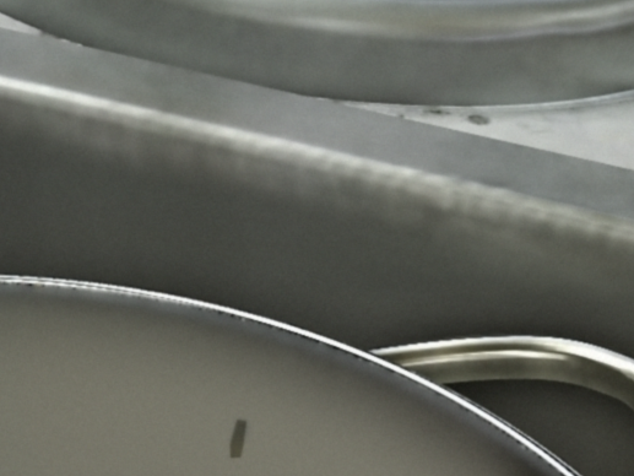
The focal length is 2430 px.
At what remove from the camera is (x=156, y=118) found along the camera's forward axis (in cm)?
28.6

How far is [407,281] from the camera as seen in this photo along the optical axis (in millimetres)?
284

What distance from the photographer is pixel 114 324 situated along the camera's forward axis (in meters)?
0.261

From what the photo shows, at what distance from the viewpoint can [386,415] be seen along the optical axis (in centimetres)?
25.4

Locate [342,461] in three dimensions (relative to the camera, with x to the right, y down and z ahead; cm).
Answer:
(0.3, 2.4, 25.9)

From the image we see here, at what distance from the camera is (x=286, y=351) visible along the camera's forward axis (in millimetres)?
257

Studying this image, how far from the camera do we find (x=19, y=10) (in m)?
0.309

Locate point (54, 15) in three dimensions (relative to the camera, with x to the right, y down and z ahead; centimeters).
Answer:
(-3.3, -2.8, 30.6)

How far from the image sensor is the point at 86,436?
0.267 m

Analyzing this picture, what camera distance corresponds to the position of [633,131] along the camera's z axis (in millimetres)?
303

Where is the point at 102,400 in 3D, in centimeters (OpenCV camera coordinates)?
(-2.3, 1.8, 26.5)

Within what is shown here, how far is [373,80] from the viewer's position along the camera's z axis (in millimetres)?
300
